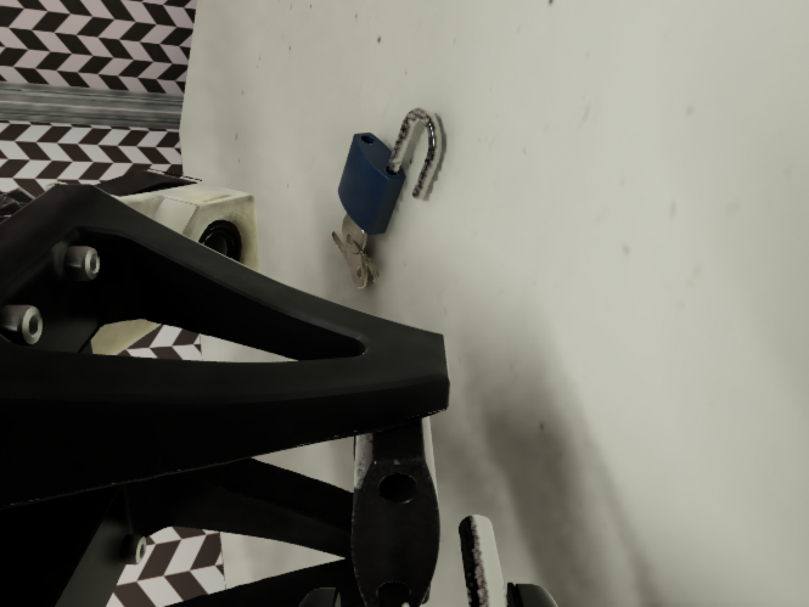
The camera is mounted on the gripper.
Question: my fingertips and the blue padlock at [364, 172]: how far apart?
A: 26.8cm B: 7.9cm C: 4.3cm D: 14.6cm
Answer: D

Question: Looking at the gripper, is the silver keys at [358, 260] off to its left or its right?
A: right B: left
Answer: B

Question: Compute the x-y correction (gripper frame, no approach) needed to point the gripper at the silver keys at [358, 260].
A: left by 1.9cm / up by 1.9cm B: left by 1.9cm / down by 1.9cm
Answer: B

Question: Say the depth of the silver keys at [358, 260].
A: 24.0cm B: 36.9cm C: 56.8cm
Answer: A

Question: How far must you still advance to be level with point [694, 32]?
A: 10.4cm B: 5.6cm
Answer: B

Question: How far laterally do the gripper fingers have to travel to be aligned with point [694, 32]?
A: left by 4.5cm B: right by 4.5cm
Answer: B

